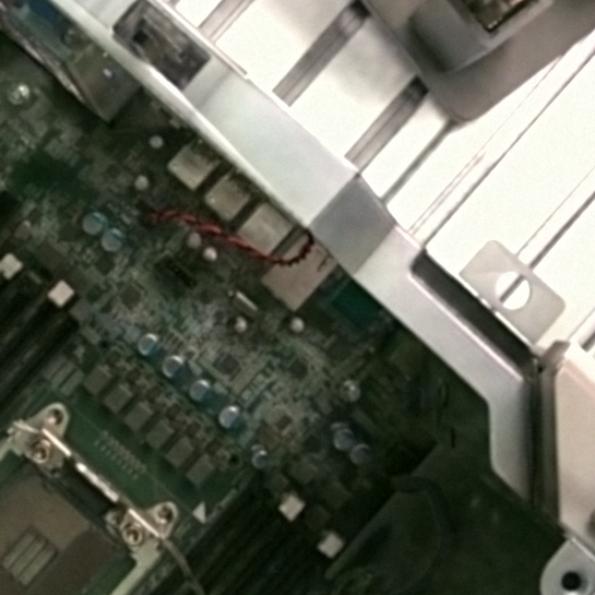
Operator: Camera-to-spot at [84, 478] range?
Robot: It's roughly 13.1in from the lens.
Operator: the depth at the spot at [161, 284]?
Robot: Somewhere near 13.1in.
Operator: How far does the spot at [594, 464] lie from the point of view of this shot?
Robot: It's 8.0in away.
